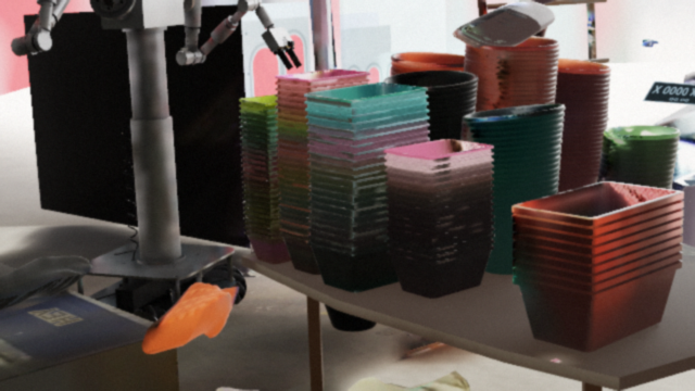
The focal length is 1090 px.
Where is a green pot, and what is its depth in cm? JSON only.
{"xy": [626, 133], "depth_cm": 332.3}
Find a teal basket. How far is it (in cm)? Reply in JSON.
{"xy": [374, 88], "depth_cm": 329.6}
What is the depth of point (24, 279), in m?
3.130
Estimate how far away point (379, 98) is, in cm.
303.6
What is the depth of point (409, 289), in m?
3.099
